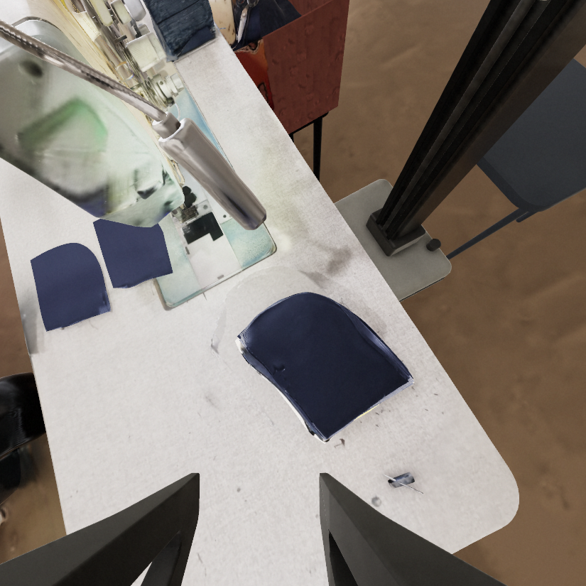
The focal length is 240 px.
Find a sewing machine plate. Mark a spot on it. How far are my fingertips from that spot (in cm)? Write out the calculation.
Where the fingertips would meet: at (259, 491), depth ~ 7.9 cm
Sewing machine plate: at (216, 262), depth ~ 35.8 cm
Ahead = object depth - fingertip depth = 35.8 - 7.9 = 27.9 cm
Right of the fingertips ~ -8.6 cm
Down from the fingertips ~ -10.7 cm
Total distance = sqrt(ahead**2 + right**2 + down**2) = sqrt(27.9**2 + (-8.6)**2 + (-10.7)**2) = 31.1 cm
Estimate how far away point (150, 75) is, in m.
0.418
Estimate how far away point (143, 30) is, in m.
0.383
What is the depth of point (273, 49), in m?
0.556
